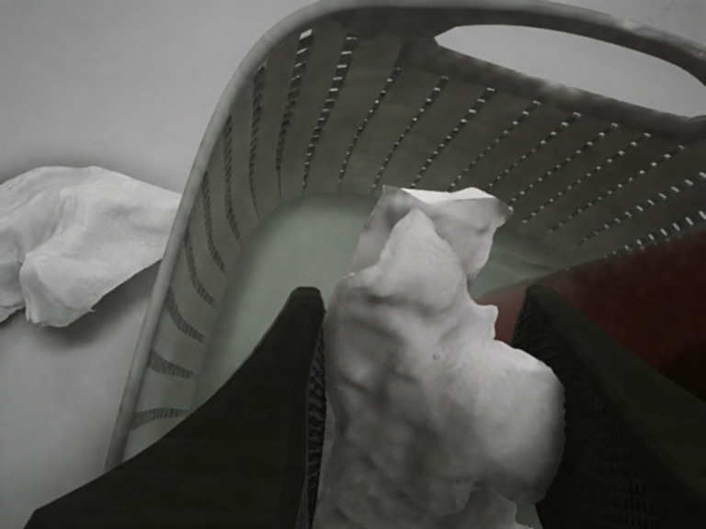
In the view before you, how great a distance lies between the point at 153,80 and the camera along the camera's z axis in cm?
21.4

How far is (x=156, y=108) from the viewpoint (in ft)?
0.697

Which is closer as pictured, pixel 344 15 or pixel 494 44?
pixel 344 15

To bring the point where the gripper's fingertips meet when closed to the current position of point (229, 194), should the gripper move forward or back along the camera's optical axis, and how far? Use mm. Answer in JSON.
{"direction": "forward", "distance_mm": 48}

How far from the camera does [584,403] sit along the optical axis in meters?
0.088

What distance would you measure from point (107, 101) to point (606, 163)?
14.5 centimetres

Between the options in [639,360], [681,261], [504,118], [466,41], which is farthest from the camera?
[466,41]

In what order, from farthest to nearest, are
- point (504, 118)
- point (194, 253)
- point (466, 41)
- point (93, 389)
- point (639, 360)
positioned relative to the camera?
point (466, 41) > point (93, 389) > point (504, 118) > point (194, 253) > point (639, 360)

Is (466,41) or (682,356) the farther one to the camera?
(466,41)

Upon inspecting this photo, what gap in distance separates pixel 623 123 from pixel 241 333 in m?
0.119

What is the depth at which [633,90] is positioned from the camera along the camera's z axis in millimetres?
255

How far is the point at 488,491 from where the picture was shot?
0.126m

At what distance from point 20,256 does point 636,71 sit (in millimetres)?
218

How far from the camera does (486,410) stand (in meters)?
0.094

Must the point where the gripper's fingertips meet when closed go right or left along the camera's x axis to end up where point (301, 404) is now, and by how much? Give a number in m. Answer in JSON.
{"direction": "left", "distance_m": 0.018}

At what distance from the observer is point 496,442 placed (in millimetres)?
94

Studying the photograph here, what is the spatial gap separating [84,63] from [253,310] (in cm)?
9.1

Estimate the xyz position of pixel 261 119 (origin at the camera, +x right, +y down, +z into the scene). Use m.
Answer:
(-0.020, -0.032, 0.153)

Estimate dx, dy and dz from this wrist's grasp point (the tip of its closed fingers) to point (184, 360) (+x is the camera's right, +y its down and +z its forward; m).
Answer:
(-0.055, 0.014, 0.057)

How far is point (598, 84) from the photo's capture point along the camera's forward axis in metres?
0.252

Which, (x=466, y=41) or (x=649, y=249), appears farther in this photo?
(x=466, y=41)

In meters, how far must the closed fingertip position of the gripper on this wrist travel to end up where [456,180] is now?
0.092

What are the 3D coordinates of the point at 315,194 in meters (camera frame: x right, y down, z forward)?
(-0.011, -0.022, 0.214)

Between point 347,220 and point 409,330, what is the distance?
128mm

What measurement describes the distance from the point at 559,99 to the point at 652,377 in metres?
0.090

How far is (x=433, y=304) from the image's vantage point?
9.1 centimetres

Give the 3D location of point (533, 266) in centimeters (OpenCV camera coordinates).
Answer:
(6.1, 0.1, 23.2)
